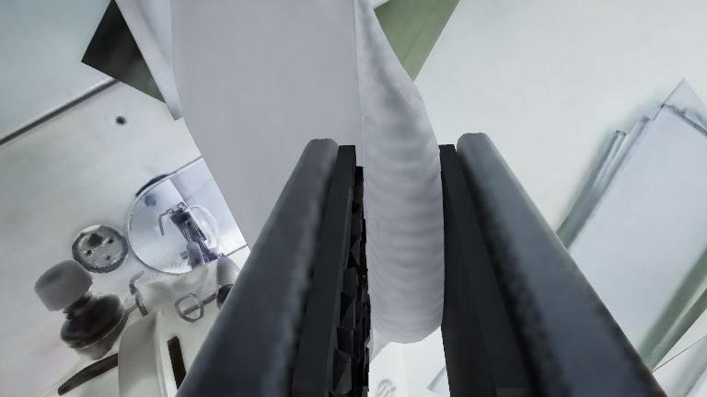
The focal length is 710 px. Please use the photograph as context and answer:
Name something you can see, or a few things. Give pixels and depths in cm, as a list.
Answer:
- round metal disc (99, 256): 39.5 cm

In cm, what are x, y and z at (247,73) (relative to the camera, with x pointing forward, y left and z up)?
(18.0, 2.7, 3.2)

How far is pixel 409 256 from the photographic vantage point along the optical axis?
0.079 m

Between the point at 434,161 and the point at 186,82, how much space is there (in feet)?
0.716

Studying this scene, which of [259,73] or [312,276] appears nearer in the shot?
[312,276]

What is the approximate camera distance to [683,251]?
1.779ft

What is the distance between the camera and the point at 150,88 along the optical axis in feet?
1.214

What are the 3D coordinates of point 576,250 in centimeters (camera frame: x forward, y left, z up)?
(50.3, -15.9, -3.7)

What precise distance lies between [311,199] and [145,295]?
0.239 metres

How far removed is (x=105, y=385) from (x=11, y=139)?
179mm

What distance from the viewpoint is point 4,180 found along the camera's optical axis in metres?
0.365

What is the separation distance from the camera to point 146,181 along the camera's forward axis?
1.282 ft

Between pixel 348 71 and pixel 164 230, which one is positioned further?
pixel 164 230

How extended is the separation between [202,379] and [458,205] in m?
0.034

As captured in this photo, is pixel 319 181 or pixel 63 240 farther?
pixel 63 240

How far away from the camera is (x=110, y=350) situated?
0.865ft

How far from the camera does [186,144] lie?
390 millimetres

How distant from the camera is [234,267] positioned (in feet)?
1.070
